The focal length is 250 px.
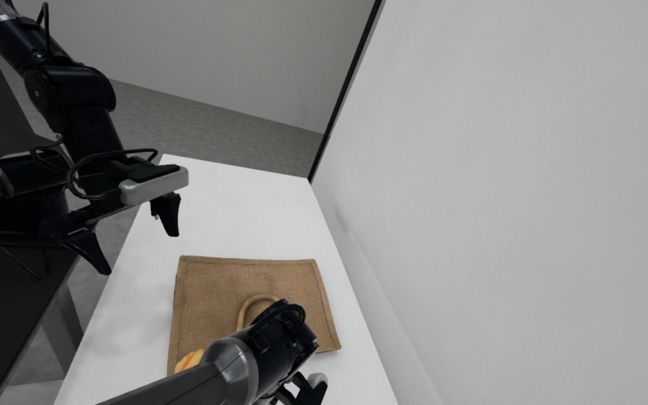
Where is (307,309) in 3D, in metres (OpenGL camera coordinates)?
(-0.041, -0.275, -0.650)

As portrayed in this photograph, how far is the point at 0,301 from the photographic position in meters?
0.407

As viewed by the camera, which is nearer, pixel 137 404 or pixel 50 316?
pixel 137 404

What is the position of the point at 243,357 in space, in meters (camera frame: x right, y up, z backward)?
(-0.063, -0.121, -0.199)

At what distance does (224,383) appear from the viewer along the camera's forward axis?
0.608 feet

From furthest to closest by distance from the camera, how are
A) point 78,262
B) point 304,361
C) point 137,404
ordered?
1. point 78,262
2. point 304,361
3. point 137,404

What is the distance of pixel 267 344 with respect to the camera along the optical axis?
21.7cm

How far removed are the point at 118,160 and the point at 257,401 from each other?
36.4 centimetres

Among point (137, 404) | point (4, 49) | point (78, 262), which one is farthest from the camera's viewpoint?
point (78, 262)

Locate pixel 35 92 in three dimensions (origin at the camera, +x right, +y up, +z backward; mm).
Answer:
(-328, 125, -289)

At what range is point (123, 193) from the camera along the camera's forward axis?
29.6 centimetres

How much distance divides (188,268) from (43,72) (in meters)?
0.441

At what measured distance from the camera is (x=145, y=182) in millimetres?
309

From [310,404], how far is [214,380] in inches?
8.61

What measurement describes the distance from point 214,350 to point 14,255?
54.4cm

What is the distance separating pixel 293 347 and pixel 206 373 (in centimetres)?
9.1

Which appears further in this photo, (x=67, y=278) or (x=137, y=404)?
(x=67, y=278)

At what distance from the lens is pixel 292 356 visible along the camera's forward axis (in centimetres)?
24.7

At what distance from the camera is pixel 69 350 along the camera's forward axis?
585 millimetres

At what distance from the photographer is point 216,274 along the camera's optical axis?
0.628 m

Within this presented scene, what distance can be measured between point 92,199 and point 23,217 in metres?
0.342

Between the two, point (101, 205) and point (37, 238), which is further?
point (37, 238)

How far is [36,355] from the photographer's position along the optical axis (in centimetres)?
97.7
